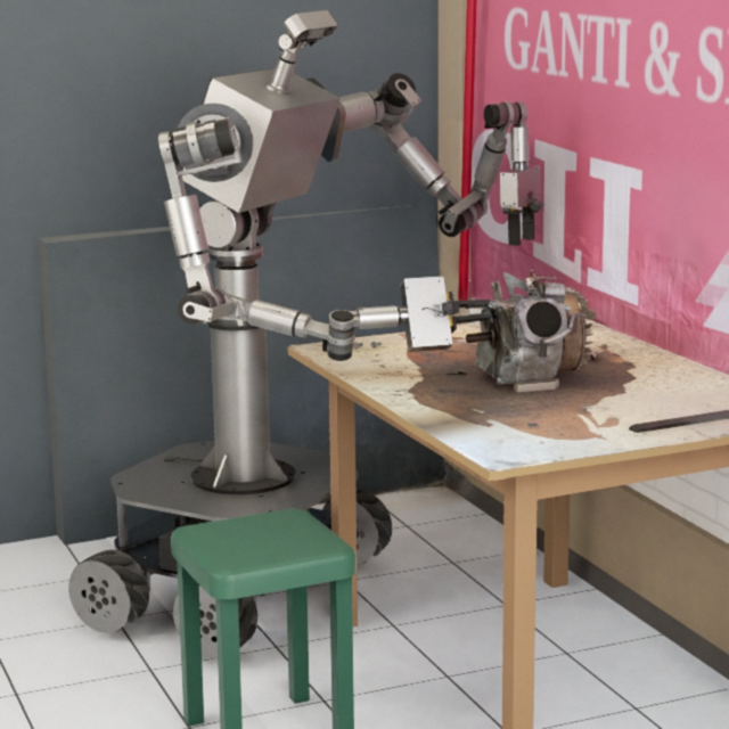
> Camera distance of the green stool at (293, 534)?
~10.9 feet
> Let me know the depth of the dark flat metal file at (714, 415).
~10.5 feet
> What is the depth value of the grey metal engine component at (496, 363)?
~11.3 feet
